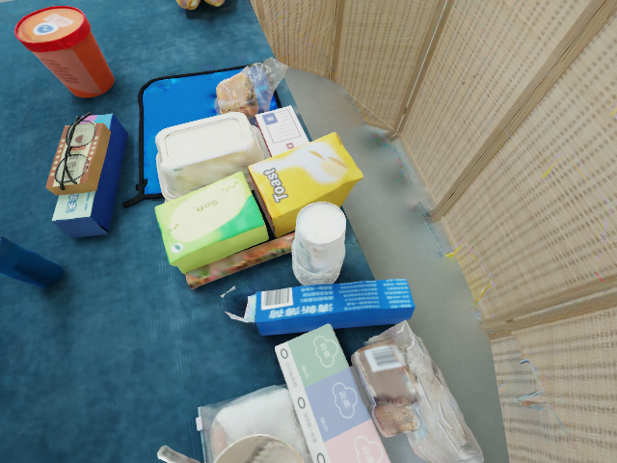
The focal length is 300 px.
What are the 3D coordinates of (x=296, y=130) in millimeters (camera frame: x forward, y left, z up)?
(520, 21, 177)

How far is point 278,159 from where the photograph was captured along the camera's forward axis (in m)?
0.449

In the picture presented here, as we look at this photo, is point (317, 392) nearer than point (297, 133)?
Yes

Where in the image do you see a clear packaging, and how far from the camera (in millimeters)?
[399,381], 320 millimeters

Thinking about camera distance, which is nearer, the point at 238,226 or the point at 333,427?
the point at 333,427

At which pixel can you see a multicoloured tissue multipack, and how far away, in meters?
(320, 394), 0.329 meters

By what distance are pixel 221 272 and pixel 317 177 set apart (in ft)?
0.636

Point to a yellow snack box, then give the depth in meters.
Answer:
(282, 185), 0.431 meters

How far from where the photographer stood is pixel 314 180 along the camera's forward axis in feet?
1.415

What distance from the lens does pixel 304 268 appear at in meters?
0.375

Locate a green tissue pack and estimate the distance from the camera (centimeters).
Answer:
[192,228], 39.7 centimeters

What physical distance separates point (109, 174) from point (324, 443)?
1.644ft

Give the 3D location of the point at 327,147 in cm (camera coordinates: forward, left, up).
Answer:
(45.3, -2.9, 12.9)

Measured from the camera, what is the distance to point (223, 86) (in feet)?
1.766

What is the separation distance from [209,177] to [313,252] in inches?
9.26

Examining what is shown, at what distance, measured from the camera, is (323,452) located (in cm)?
30.5

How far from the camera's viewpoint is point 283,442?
0.290 m

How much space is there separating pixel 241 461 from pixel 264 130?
0.469 metres

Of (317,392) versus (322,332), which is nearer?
(317,392)

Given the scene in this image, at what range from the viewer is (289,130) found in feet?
1.706

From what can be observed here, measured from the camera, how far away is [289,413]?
35.6 centimetres

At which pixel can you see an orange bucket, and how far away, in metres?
(72,67), 0.547 metres
